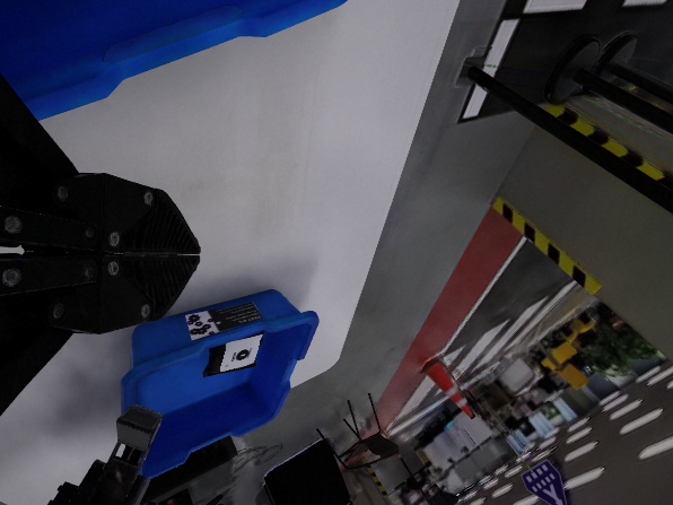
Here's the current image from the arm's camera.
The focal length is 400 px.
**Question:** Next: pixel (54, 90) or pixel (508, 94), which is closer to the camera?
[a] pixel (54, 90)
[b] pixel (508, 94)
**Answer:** a

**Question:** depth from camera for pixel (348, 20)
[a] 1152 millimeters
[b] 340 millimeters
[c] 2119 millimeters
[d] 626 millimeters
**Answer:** b

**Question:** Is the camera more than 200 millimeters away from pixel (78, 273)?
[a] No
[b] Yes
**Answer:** a

